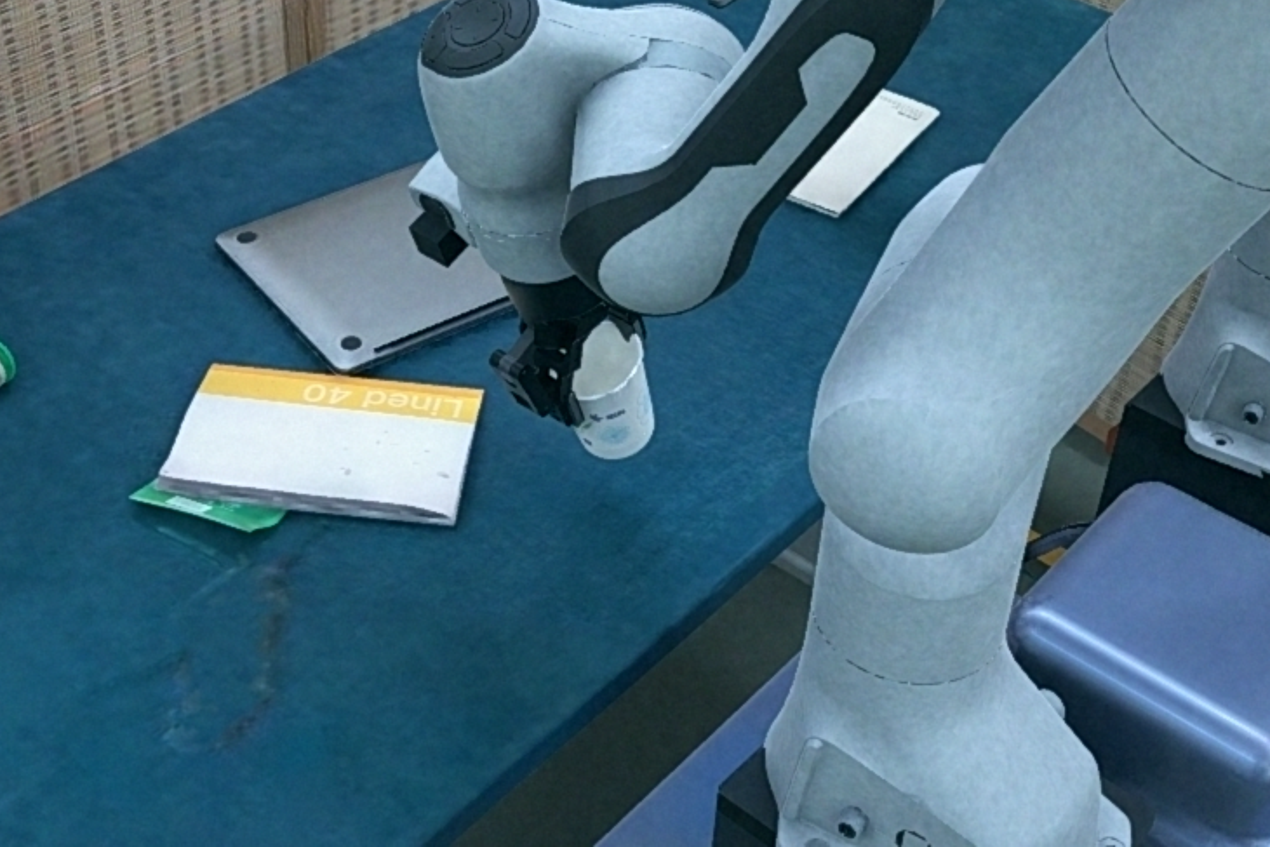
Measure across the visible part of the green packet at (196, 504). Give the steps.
Physical span ≈ 10.0 cm
Edge pixels: (137, 491), (276, 522)
Span in pixels = √((276 − 137)² + (522 − 491)²) = 142 px
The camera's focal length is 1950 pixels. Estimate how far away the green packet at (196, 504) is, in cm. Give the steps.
Depth = focal length × physical span ÷ span in pixels = 1950 × 10.0 ÷ 142 = 137.3 cm
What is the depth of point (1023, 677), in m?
1.13
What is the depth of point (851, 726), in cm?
109.8
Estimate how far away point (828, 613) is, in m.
1.08
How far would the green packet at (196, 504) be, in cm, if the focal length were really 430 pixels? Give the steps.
Depth = focal length × physical span ÷ span in pixels = 430 × 10.0 ÷ 142 = 30.3 cm
